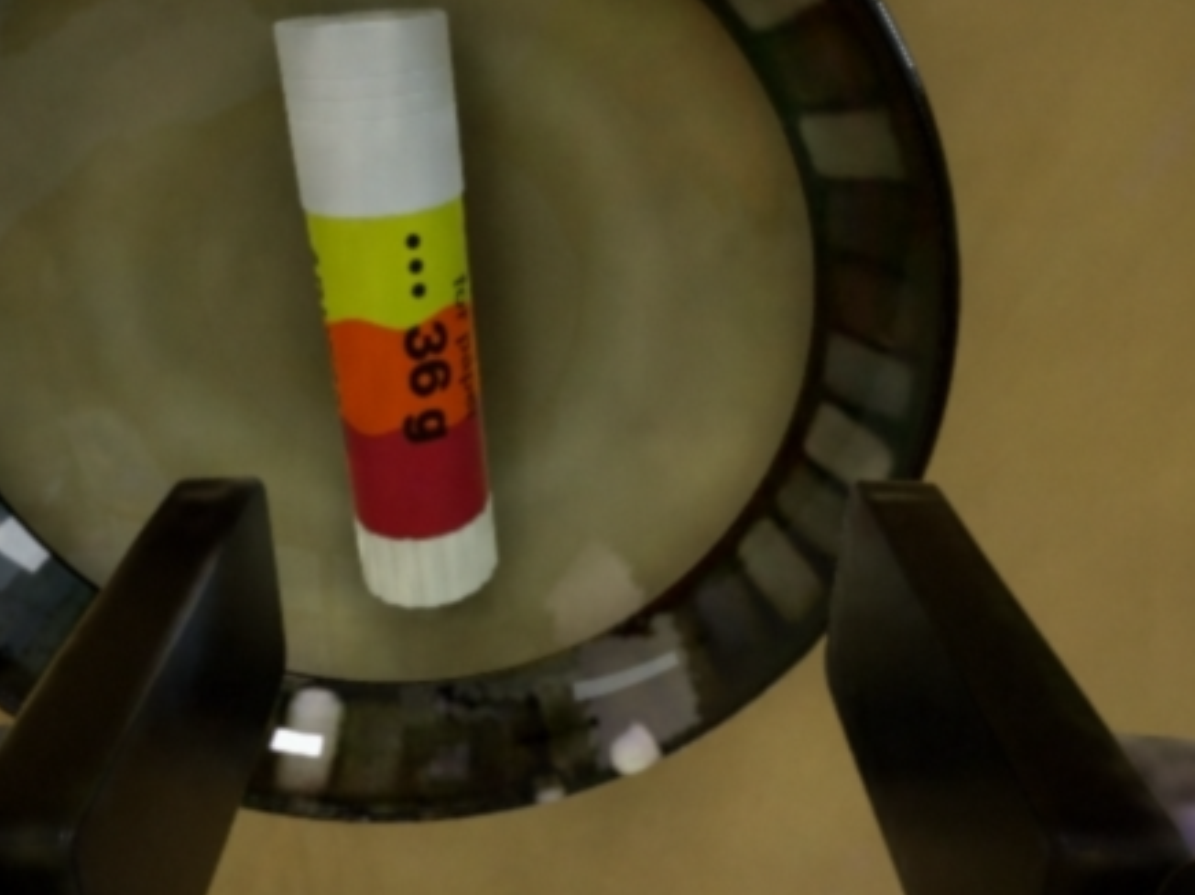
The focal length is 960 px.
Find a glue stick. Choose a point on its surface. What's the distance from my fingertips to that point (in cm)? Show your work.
Where the fingertips would meet: pixel (552, 552), depth ≈ 8.9 cm
Glue stick: pixel (418, 366), depth ≈ 17.5 cm
Forward = object depth - fingertip depth = 17.5 - 8.9 = 8.6 cm
Right of the fingertips ≈ -2.4 cm
Down from the fingertips ≈ -1.5 cm
Total distance = sqrt(forward^2 + right^2 + down^2) = sqrt(8.6^2 + (-2.4)^2 + (-1.5)^2) = 9.1 cm
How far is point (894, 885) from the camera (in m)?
0.293
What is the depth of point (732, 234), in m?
0.183
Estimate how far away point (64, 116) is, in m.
0.177
